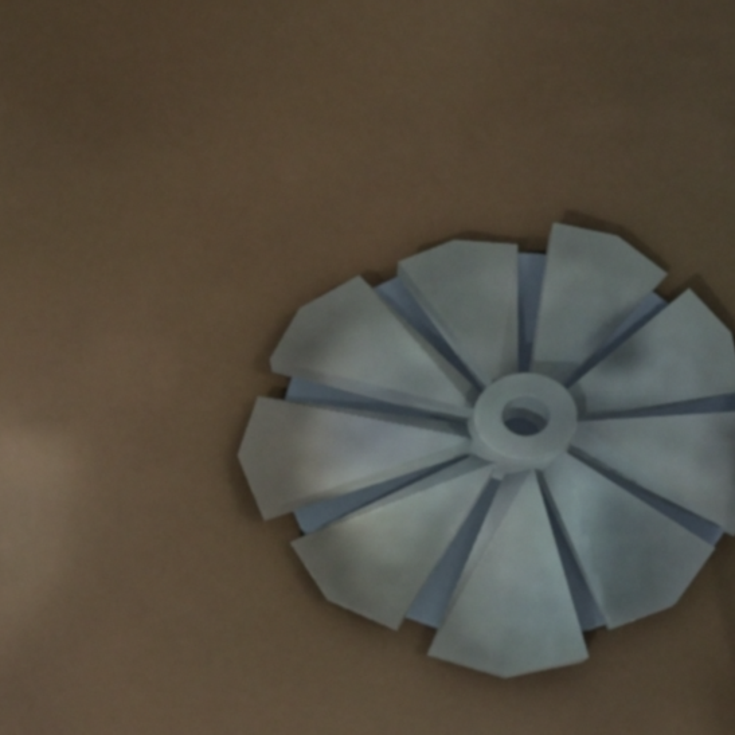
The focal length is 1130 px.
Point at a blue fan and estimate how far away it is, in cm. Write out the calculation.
Location: (590, 485)
Opposite edges: (307, 568), (713, 314)
Span in the image = √((713 - 307)² + (568 - 314)²) = 479 px
Physical span ≈ 10.6 cm
Depth = focal length · physical span / span in the image = 1130 · 10.6 / 479 = 25.0 cm
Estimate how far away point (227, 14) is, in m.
0.286
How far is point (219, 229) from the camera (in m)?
0.263
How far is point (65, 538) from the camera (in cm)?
23.4
